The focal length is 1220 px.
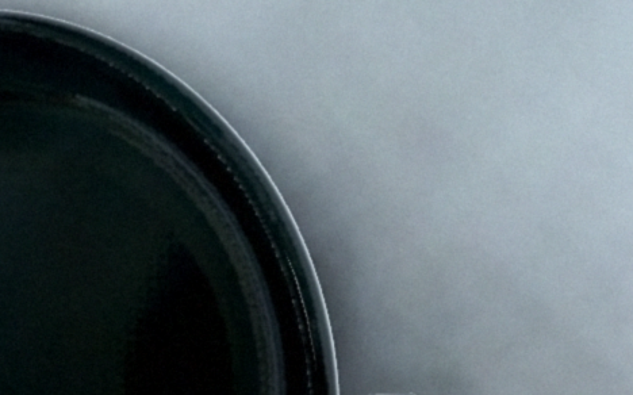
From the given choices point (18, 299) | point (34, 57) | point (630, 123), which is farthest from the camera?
point (18, 299)

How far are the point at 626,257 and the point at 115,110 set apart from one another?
8.8cm

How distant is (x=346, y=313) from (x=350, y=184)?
0.071ft

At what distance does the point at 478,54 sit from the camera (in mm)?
189

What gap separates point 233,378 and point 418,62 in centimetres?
6.2

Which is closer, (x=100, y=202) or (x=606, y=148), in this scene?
(x=606, y=148)

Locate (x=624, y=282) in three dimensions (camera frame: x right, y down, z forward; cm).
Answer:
(4.6, 1.3, 18.5)

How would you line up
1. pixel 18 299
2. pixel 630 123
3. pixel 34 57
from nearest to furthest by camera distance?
pixel 630 123, pixel 34 57, pixel 18 299

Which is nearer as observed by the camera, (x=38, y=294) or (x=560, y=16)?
(x=560, y=16)

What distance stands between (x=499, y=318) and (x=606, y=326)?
1.7cm

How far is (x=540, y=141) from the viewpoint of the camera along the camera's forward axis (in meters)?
0.187

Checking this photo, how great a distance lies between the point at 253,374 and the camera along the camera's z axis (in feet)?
0.677

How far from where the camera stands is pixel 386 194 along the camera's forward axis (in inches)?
7.81

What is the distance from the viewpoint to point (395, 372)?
0.202 metres

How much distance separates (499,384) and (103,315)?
0.072 meters

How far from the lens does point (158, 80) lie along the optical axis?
7.36 inches

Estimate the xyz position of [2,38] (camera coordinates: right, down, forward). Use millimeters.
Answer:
(-52, -26, 201)

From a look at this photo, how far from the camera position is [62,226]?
0.719ft

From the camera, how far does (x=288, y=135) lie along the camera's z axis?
0.204 metres

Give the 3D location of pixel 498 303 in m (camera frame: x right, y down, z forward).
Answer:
(0.029, 0.017, 0.193)

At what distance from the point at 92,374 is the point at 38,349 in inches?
0.49

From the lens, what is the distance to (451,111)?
0.630 feet
